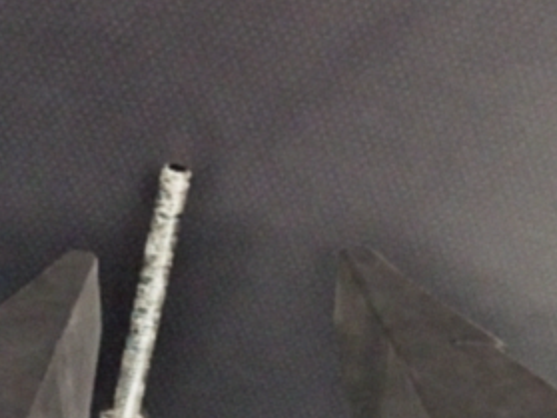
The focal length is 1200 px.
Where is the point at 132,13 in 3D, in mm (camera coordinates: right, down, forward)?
(-18, -25, 150)

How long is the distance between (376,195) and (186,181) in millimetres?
27

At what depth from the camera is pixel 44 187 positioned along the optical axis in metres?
0.161

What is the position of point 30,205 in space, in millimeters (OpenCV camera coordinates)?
(-34, -1, 163)

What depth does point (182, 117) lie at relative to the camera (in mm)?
158

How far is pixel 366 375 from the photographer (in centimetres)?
13.6

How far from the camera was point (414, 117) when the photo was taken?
0.526ft

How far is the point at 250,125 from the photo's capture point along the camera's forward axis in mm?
159

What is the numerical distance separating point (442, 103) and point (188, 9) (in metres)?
0.036

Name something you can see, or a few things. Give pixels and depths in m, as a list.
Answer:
- silver screw (128,417): 0.174 m

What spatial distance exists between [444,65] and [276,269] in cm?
3.7

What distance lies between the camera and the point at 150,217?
0.165 m

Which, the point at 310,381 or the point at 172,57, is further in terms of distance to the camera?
the point at 310,381

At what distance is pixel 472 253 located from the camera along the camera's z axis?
0.562ft

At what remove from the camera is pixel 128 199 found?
16.3cm

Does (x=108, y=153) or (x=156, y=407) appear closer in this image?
(x=108, y=153)

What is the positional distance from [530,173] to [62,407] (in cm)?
7.3
